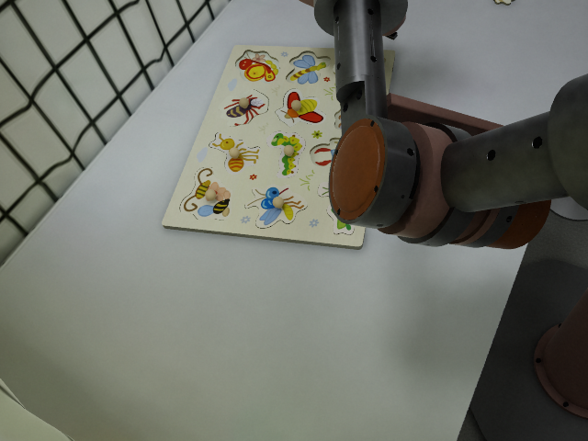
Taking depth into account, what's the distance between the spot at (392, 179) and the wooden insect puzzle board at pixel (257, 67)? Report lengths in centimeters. About 50.1 cm
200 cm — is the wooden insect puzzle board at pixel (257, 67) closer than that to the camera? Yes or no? Yes
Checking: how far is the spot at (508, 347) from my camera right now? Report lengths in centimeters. About 121.7 cm
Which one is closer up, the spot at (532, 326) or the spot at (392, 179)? The spot at (392, 179)
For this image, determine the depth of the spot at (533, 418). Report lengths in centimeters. About 113.3 cm
